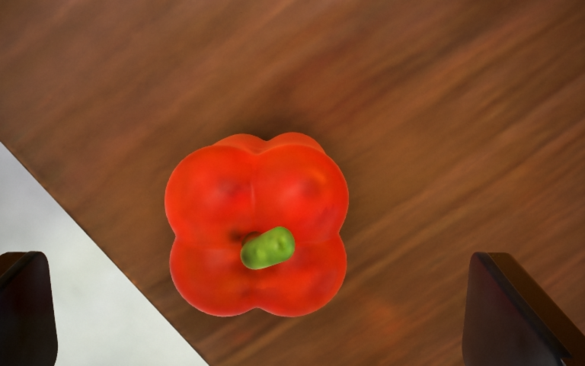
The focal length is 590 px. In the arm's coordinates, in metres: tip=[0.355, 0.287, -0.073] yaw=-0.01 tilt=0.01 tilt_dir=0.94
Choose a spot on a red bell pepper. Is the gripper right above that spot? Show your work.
Red bell pepper: pixel (280, 225)
Spot straight below the gripper: (262, 262)
Gap right in the image: about 0.003 m
Gap up in the image: about 0.003 m
Image right, in the arm's axes = (cos(yaw), sin(yaw)) = (cos(-0.01), sin(-0.01)) = (1.000, -0.010)
Image up, in the arm's axes = (-sin(yaw), cos(yaw)) = (0.010, 1.000)
Move = gap right * image right + gap up * image up = 0.003 * (1.000, -0.010) + 0.003 * (0.010, 1.000) = (0.003, 0.003) m
Target = tip + move = (0.355, 0.287) + (0.003, 0.003) = (0.358, 0.290) m
Distance to move = sqrt(0.003^2 + 0.003^2) = 0.004 m
Lined up (within 0.02 m)? 0.004 < 0.02, so yes
